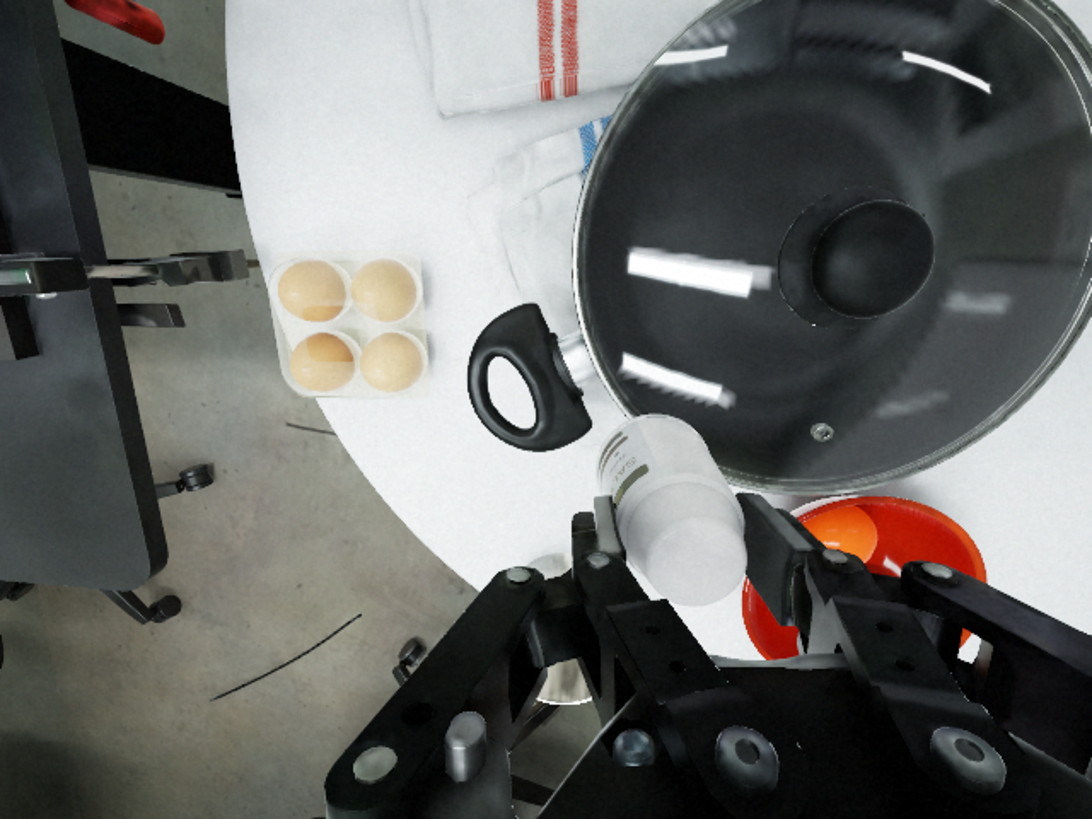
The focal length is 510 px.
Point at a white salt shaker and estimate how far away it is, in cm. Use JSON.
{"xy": [702, 514], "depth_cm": 13.5}
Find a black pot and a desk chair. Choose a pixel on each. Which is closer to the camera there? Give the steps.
Black pot: pixel (563, 406), depth ≈ 28.2 cm
Desk chair: pixel (125, 599), depth ≈ 125.2 cm
Depths: 28.2 < 125.2
Closer: black pot
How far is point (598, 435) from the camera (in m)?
0.388
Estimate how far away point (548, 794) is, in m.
1.327
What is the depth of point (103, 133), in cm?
36.4
